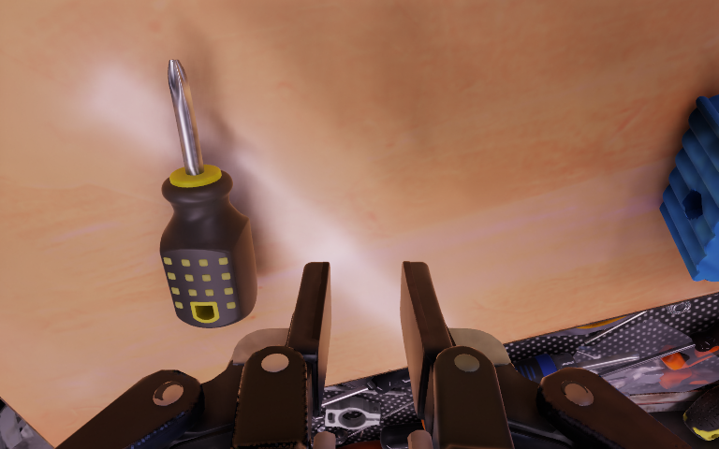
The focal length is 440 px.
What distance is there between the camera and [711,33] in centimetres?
14.6

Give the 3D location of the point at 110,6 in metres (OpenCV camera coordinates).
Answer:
(-0.081, -0.071, 0.143)

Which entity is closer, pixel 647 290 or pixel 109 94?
pixel 109 94

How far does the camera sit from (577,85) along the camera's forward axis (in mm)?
154

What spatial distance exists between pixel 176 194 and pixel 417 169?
8.7cm

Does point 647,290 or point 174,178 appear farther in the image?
point 647,290

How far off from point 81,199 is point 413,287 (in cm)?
14.3

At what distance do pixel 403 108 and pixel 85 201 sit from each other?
0.131 metres

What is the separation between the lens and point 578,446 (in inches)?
3.10

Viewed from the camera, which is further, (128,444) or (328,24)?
(328,24)

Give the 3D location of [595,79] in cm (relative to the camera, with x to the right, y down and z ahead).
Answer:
(8.2, -5.0, 15.3)

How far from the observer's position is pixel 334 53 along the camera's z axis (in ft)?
0.491

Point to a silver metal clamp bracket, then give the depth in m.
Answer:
(373, 412), 0.403 m

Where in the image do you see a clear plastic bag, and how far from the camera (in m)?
[695,371], 0.367 m

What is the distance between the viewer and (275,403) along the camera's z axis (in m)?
0.076

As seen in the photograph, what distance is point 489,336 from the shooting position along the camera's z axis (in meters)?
0.101

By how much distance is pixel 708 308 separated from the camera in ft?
1.165

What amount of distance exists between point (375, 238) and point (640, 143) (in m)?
0.106

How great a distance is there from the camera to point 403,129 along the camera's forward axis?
0.162 m
